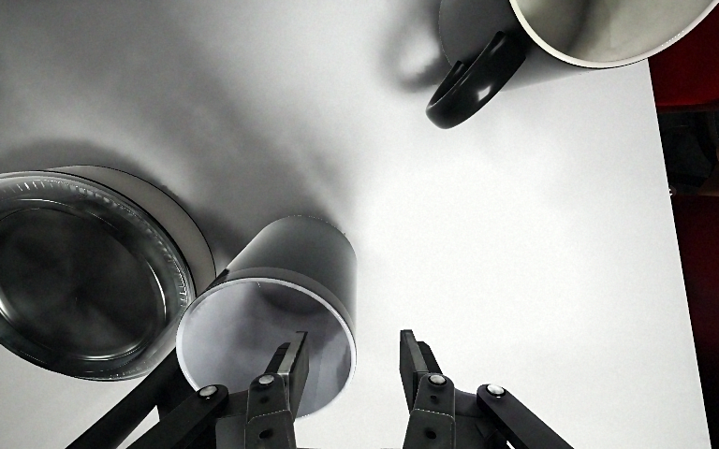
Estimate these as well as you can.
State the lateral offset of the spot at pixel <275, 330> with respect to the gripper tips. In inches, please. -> Left by 2 inches
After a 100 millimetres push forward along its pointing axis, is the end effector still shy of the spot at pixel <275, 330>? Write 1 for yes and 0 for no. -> 0
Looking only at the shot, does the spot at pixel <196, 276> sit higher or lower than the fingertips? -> Higher
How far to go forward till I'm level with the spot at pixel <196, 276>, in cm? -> 6 centimetres
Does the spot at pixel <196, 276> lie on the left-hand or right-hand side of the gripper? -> Left
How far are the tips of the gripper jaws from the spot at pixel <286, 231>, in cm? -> 8 centimetres
